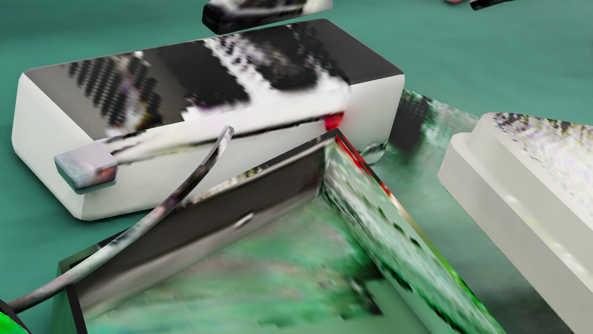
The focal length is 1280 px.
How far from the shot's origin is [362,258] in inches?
18.70

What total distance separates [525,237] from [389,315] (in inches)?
2.53

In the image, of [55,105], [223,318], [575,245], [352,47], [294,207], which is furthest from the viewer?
[352,47]

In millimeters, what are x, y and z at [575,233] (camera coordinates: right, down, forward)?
(86, 21, 395)

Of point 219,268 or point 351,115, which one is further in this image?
point 351,115

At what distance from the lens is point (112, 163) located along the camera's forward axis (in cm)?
42.7

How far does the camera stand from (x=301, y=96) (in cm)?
49.4

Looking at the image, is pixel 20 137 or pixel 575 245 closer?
pixel 575 245

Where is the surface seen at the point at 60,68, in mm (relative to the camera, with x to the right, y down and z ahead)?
(-88, -37, 479)

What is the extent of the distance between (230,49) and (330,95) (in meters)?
0.05

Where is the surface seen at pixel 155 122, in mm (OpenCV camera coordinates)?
(-50, -16, 458)

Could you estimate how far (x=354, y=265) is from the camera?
0.47 m

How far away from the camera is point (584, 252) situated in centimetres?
38.9

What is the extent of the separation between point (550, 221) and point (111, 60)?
0.18 m

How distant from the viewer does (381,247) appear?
469 mm

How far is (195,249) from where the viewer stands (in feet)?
1.46

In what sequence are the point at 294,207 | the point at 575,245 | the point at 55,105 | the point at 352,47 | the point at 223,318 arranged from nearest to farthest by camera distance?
the point at 575,245
the point at 223,318
the point at 55,105
the point at 294,207
the point at 352,47

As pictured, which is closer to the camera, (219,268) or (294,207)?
(219,268)

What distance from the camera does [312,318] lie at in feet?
1.43

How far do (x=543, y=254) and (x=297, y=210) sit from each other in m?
0.12

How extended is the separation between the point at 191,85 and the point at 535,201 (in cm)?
14.2

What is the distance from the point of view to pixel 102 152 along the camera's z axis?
1.412 feet

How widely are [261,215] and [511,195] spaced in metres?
0.10
